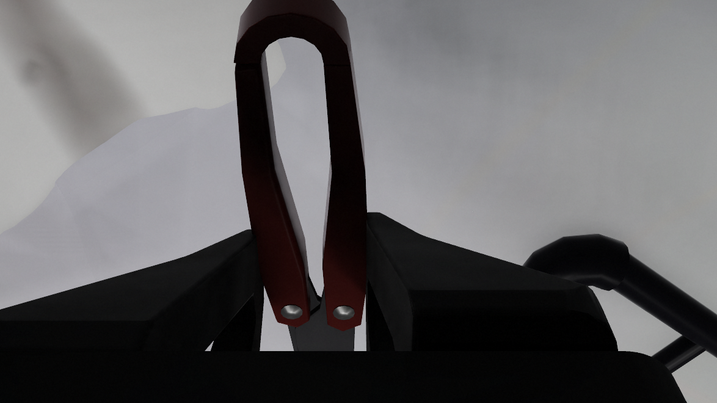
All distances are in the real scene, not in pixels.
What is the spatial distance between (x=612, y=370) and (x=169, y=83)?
0.551 ft

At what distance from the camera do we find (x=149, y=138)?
23.7cm

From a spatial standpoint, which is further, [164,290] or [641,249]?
[641,249]

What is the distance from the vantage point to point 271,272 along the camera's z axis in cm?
15.8

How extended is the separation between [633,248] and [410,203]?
0.203ft

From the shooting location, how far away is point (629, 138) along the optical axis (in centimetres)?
21.1

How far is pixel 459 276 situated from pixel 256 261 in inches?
2.60

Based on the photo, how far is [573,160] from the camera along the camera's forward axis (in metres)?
0.219

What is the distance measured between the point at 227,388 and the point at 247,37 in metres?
0.061

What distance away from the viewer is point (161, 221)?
0.243 m

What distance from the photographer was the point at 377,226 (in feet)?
0.451

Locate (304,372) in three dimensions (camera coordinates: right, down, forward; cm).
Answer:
(-0.5, 1.6, 8.1)

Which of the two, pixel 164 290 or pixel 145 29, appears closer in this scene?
pixel 164 290

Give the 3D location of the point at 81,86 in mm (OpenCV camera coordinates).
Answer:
(-72, -30, 226)

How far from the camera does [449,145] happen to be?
22.4 centimetres

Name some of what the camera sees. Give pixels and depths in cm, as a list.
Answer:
- black hanger [622,271]: 21.0 cm
- small red thread scissors [295,16]: 12.3 cm

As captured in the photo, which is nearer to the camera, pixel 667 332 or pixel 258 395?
pixel 258 395

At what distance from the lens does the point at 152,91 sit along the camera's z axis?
0.227 meters
